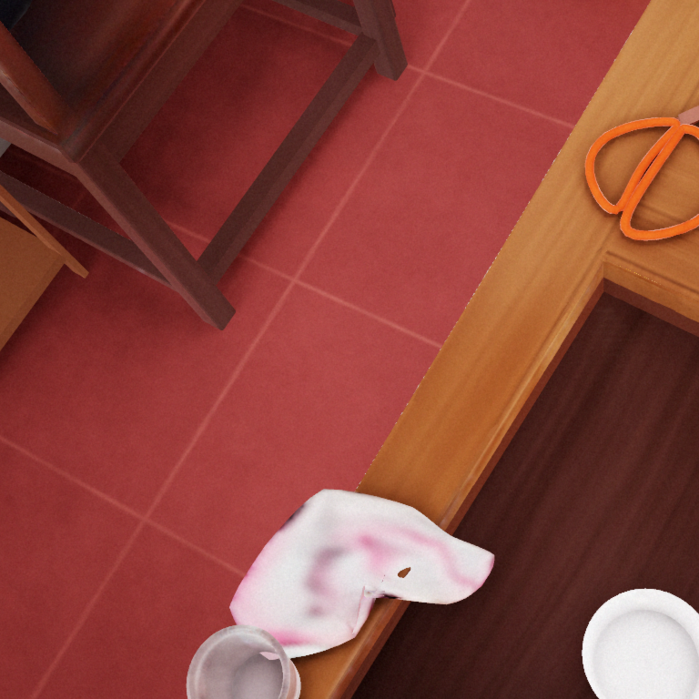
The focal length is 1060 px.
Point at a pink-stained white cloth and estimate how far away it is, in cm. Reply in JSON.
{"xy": [313, 591], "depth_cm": 64.0}
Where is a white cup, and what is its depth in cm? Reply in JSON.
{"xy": [630, 653], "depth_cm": 65.2}
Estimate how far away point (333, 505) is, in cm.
65.2
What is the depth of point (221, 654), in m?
0.61
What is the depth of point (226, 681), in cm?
62.1
